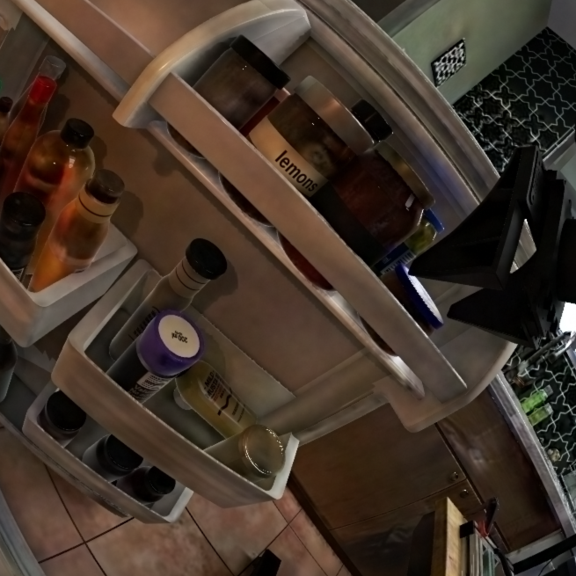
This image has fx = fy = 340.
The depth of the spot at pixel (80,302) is 13.8 inches.
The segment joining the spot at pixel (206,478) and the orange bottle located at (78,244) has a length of 10.8 inches.
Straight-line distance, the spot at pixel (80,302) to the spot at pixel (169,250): 5.0 inches.
